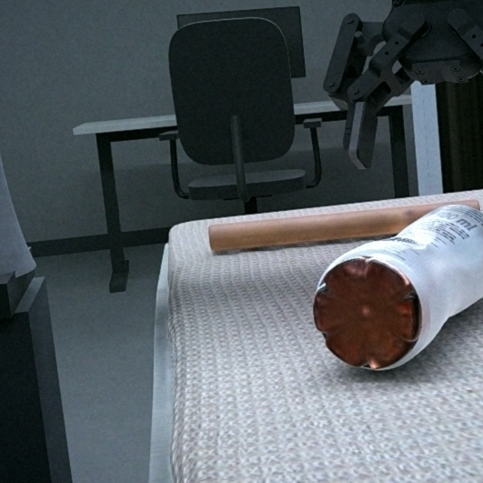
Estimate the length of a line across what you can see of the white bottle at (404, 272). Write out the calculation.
Actual size: about 5.3 cm
Edges: (387, 239), (435, 334)
Size in pixels = sqrt((435 - 387)^2 + (334 - 239)^2) = 106 px
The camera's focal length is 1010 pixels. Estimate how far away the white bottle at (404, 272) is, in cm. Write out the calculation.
Depth = focal length * actual size / size in pixels = 1010 * 5.3 / 106 = 50.5 cm
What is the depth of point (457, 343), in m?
0.543
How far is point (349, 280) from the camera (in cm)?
48.6
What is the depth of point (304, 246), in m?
0.896
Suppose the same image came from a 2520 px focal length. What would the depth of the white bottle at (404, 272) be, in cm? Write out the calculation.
Depth = focal length * actual size / size in pixels = 2520 * 5.3 / 106 = 126.0 cm
